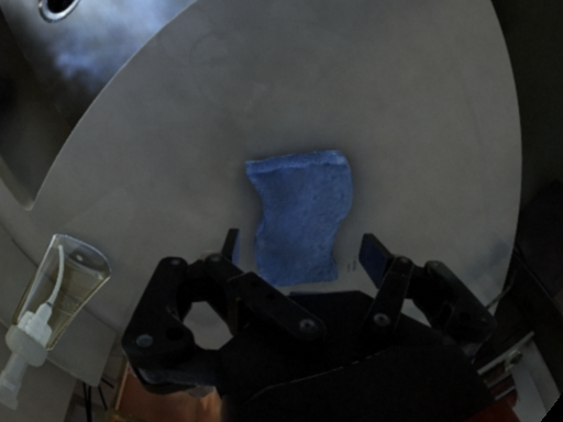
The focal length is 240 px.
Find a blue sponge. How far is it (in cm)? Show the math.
Position in the image: (288, 246)
Endpoints: (259, 223), (347, 214)
Apparent size = √((347 - 259)² + (223 - 214)²) = 88 px
True size ≈ 6.3 cm
Distance from the camera = focal length × true size / apparent size = 240 × 6.3 / 88 = 17.2 cm
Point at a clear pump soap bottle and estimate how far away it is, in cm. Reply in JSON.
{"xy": [45, 317], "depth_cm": 12.1}
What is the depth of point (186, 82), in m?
0.136
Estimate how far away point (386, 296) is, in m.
0.080
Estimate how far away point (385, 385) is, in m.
0.029
